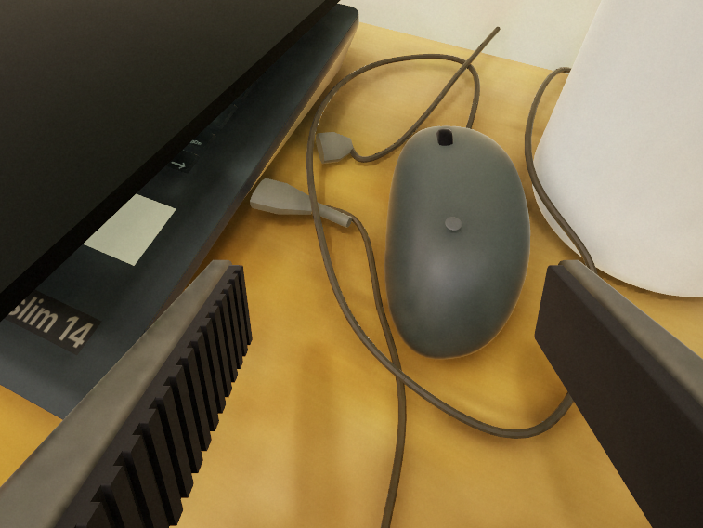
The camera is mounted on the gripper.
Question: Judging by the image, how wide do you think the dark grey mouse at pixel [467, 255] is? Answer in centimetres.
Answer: roughly 5.4 centimetres

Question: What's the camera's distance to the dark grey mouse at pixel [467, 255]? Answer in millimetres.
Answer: The camera is 145 millimetres from the dark grey mouse at pixel [467, 255].

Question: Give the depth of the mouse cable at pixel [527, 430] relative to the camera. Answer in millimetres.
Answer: That's 136 millimetres.

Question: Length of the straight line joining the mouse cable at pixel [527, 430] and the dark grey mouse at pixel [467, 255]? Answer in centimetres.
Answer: 6.1 centimetres or so.

